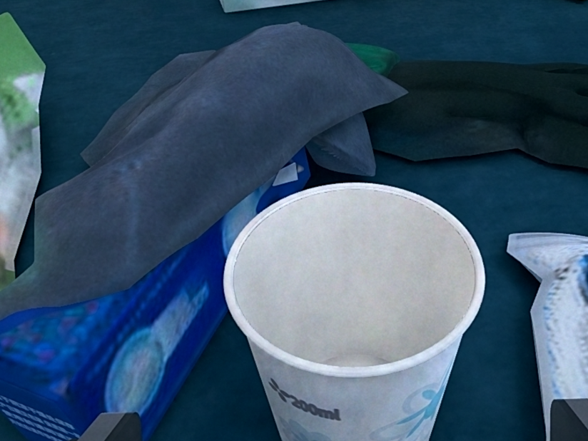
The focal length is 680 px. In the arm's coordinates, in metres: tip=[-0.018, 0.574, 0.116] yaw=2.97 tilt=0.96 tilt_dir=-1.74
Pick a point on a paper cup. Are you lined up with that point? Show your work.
Paper cup: pixel (402, 301)
Spot straight below the gripper: below the image
Gap right in the image ≈ 0.020 m
Gap up in the image ≈ 0.080 m
Image right, in the arm's axes = (cos(yaw), sin(yaw)) = (cos(2.97), sin(2.97)) = (-0.985, 0.171)
Image up, in the arm's axes = (-sin(yaw), cos(yaw)) = (-0.171, -0.985)
Move = gap right × image right + gap up × image up = 0.020 × (-0.985, 0.171) + 0.080 × (-0.171, -0.985) = (-0.033, -0.075) m
New position = tip + move = (-0.018, 0.574) + (-0.033, -0.075) = (-0.051, 0.499) m
Length of the move = √((-0.033)² + (-0.075)²) = 0.082 m
Lined up (within 0.02 m)? 0.082 ≥ 0.02, so no
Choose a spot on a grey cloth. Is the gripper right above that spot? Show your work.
Grey cloth: pixel (135, 205)
Spot straight below the gripper: below the image
Gap right in the image ≈ -0.070 m
Gap up in the image ≈ 0.095 m
Image right, in the arm's axes = (cos(yaw), sin(yaw)) = (cos(2.97), sin(2.97)) = (-0.985, 0.171)
Image up, in the arm's axes = (-sin(yaw), cos(yaw)) = (-0.171, -0.985)
Move = gap right × image right + gap up × image up = -0.070 × (-0.985, 0.171) + 0.095 × (-0.171, -0.985) = (0.053, -0.106) m
New position = tip + move = (-0.018, 0.574) + (0.053, -0.106) = (0.035, 0.468) m
Length of the move = √(0.053² + (-0.106)²) = 0.119 m
Lined up (within 0.02 m)? 0.119 ≥ 0.02, so no
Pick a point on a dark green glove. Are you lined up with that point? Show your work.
Dark green glove: pixel (467, 109)
Spot straight below the gripper: below the image
Gap right in the image ≈ 0.066 m
Gap up in the image ≈ 0.232 m
Image right, in the arm's axes = (cos(yaw), sin(yaw)) = (cos(2.97), sin(2.97)) = (-0.985, 0.171)
Image up, in the arm's axes = (-sin(yaw), cos(yaw)) = (-0.171, -0.985)
Move = gap right × image right + gap up × image up = 0.066 × (-0.985, 0.171) + 0.232 × (-0.171, -0.985) = (-0.105, -0.217) m
New position = tip + move = (-0.018, 0.574) + (-0.105, -0.217) = (-0.123, 0.357) m
Length of the move = √((-0.105)² + (-0.217)²) = 0.241 m
Lined up (within 0.02 m)? 0.241 ≥ 0.02, so no
